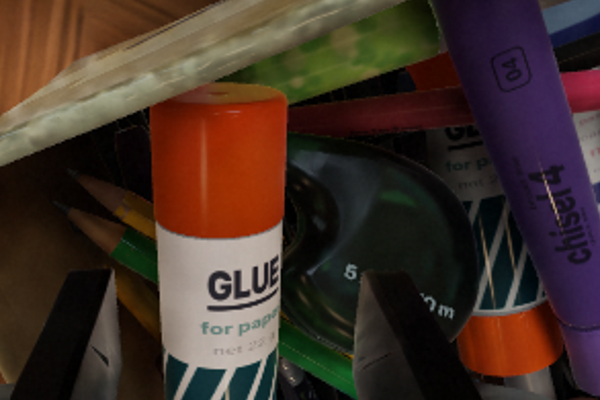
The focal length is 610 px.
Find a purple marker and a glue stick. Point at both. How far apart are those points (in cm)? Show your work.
Purple marker: pixel (504, 89), depth ≈ 12.2 cm
Glue stick: pixel (216, 353), depth ≈ 12.6 cm
Offset in the image plane ≈ 7.9 cm
Depth offset = 12.6 - 12.2 = 0.4 cm
Distance = sqrt(offset in the image plane^2 + depth offset^2) = sqrt(7.9^2 + 0.4^2) = 7.9 cm
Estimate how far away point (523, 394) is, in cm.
7.5
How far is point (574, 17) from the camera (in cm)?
14.6
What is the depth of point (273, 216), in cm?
12.0
